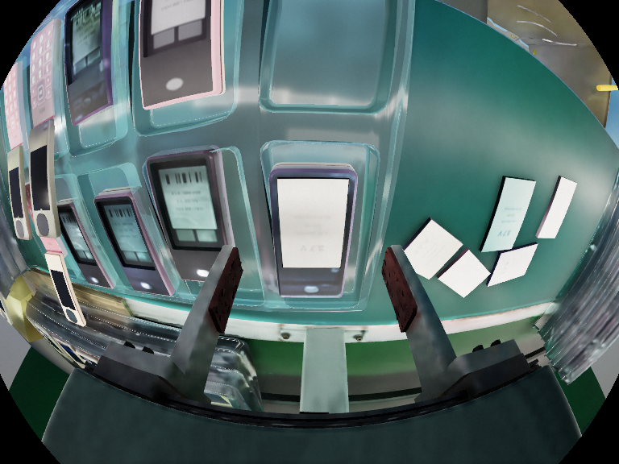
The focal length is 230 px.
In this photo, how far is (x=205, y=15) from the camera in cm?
8.1

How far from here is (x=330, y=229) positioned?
5.94 inches

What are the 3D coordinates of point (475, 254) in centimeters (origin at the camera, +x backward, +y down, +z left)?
(-19.1, 2.3, -16.3)

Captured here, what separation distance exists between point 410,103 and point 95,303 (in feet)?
1.412

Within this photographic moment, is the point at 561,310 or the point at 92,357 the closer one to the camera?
the point at 92,357

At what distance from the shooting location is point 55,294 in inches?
8.75

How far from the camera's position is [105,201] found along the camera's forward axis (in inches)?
5.54

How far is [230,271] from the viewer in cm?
9.8

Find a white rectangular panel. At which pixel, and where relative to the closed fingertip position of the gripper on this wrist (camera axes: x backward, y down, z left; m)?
(319, 238), offset (-0.039, -0.010, -0.005)

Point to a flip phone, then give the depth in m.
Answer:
(186, 70), 0.095 m

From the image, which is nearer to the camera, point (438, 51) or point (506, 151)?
point (438, 51)

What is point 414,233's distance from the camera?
17.6 centimetres

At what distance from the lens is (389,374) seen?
0.362 metres

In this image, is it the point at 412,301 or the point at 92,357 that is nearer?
the point at 412,301

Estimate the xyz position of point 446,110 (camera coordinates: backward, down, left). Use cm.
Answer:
(-12.4, -8.1, -9.2)

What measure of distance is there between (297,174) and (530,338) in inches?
28.40

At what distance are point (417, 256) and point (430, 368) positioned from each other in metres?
0.134

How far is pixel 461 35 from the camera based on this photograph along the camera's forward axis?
93 millimetres

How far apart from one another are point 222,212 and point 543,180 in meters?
0.290

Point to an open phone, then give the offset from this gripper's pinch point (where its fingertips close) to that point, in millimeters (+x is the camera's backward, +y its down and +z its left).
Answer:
(50, 217), offset (0, -27, 231)
